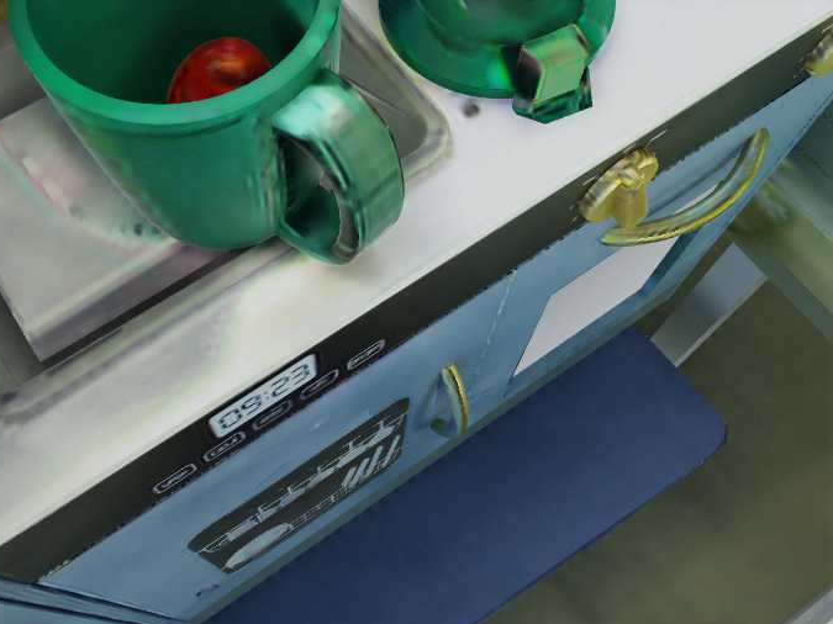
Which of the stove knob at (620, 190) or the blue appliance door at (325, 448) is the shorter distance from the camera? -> The stove knob
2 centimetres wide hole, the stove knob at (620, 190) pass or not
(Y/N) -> N
